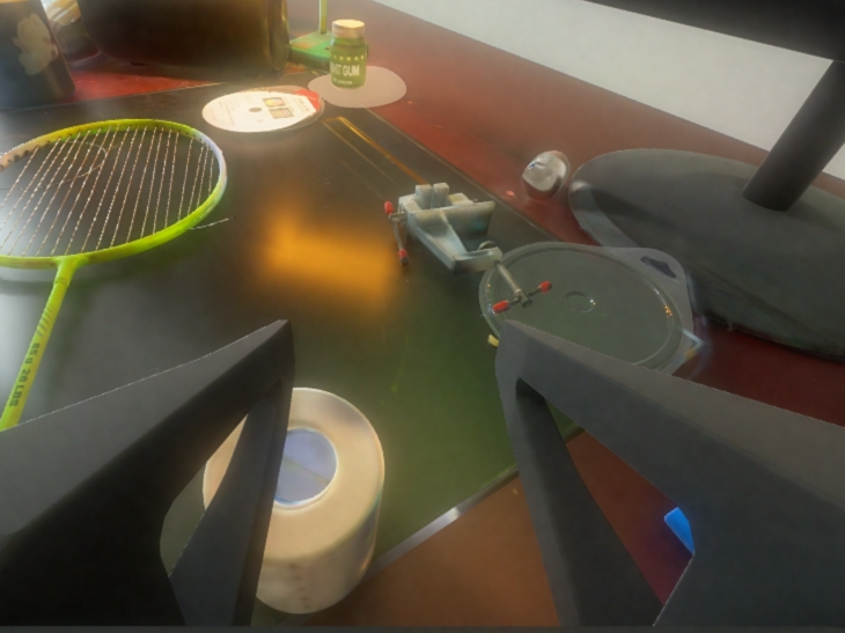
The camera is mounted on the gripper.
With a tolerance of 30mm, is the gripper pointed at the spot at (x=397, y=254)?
No.

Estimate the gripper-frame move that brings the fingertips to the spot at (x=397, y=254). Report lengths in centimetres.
Right: 1.3cm, then down: 6.9cm, then forward: 21.4cm.

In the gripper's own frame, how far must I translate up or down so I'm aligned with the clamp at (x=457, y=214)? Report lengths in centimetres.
Down: 4.2cm.

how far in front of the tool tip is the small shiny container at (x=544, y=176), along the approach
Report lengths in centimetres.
28.5cm.

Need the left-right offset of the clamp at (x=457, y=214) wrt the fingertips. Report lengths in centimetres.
Right: 5.8cm.

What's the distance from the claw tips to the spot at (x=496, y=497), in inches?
5.3in.

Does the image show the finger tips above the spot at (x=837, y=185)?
No.

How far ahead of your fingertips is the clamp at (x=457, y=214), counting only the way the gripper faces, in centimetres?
22.6cm.

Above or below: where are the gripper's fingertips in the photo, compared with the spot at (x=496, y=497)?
Above.

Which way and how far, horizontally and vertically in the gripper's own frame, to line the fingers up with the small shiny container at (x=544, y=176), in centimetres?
Right: 14.1cm, then down: 2.7cm.

